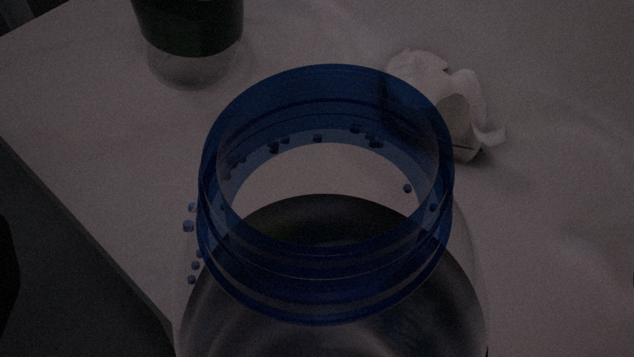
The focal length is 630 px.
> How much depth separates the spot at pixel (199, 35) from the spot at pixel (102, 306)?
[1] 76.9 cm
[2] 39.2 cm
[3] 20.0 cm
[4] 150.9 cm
1
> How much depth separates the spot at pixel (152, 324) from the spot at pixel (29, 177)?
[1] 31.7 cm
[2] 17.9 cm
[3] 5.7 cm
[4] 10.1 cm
2
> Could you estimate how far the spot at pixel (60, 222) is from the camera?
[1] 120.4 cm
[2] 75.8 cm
1
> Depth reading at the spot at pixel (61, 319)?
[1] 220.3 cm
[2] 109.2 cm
2
